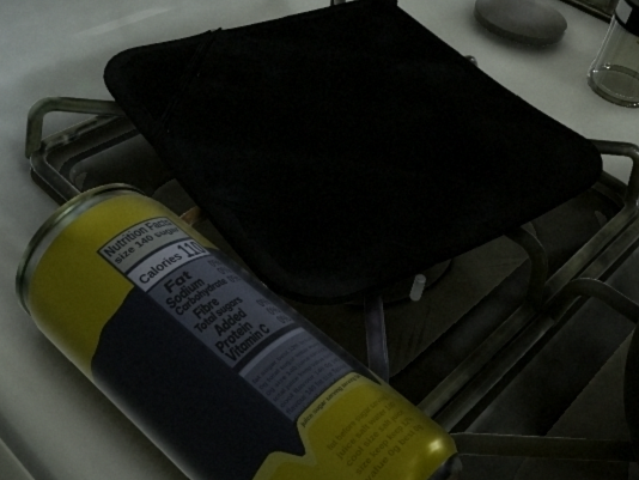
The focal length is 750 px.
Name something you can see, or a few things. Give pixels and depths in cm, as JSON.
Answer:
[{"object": "black potholder", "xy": [281, 111], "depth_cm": 32.7}, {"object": "grate", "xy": [473, 392], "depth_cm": 27.6}, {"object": "burner cap", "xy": [510, 22], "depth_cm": 48.5}, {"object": "yellow can", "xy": [300, 453], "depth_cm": 19.4}]

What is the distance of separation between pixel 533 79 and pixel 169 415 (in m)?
0.335

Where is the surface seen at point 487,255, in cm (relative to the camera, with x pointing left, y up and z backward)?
(-8.2, -0.8, -36.7)

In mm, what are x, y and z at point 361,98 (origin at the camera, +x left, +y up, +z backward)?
(-19, 64, -344)

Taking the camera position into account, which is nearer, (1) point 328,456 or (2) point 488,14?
(1) point 328,456

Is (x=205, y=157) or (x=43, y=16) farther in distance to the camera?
(x=43, y=16)

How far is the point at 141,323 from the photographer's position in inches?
8.54

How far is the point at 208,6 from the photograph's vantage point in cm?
45.5

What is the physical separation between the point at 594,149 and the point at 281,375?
0.633ft

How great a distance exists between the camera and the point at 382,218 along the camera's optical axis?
28.7 centimetres

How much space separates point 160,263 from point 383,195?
0.103 m

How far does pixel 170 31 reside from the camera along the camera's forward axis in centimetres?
43.5

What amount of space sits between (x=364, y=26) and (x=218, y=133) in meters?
0.119

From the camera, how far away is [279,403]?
200 mm

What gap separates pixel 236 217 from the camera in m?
0.277

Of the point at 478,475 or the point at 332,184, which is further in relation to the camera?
the point at 332,184

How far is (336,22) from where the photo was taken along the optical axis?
0.388 metres

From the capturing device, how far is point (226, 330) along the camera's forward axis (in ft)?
0.698
